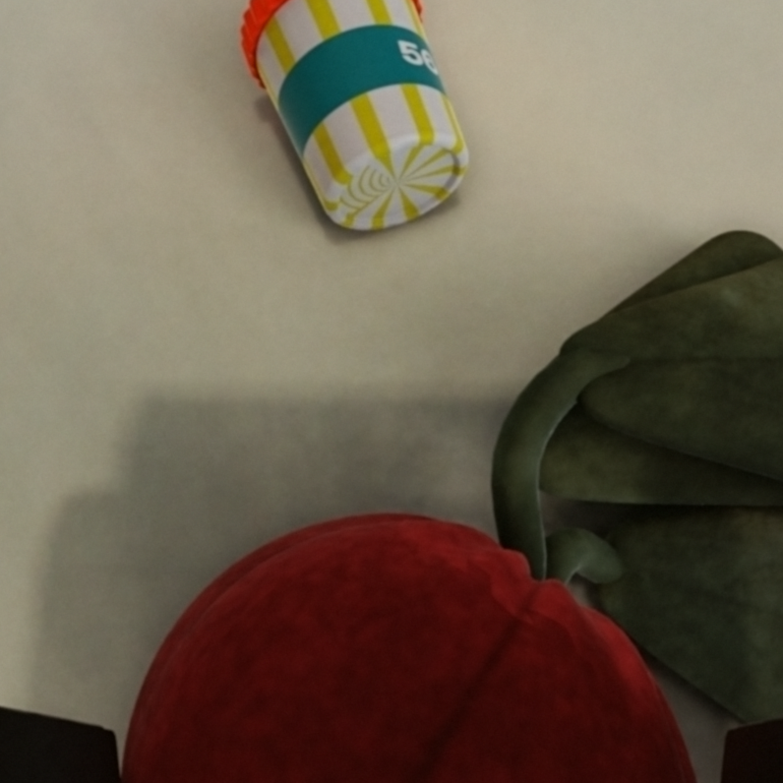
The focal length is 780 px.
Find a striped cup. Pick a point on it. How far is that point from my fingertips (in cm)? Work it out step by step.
Where the fingertips would meet: at (420, 766), depth ≈ 9.4 cm
Striped cup: at (365, 129), depth ≈ 16.0 cm
Ahead = object depth − fingertip depth = 16.0 − 9.4 = 6.6 cm
Right of the fingertips ≈ -1.1 cm
Down from the fingertips ≈ -9.6 cm
Distance = √(ahead² + right² + down²) = √(6.6² + (-1.1)² + (-9.6)²) = 11.7 cm
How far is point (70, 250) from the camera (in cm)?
18.8
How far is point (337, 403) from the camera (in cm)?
17.1
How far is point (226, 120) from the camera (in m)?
0.205
